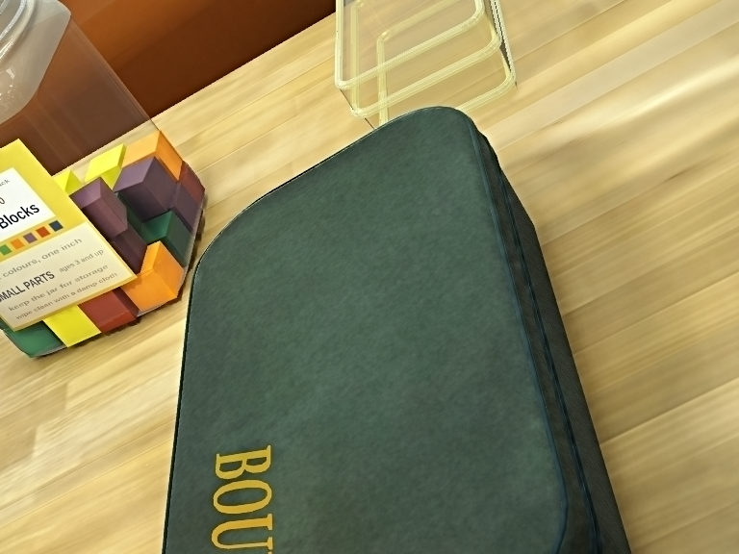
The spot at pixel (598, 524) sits 39.6 centimetres from the camera.
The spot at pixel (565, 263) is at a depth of 58.1 centimetres.
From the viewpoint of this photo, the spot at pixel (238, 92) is 90.8 centimetres away.
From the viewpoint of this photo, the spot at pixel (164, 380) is 68.2 centimetres away.
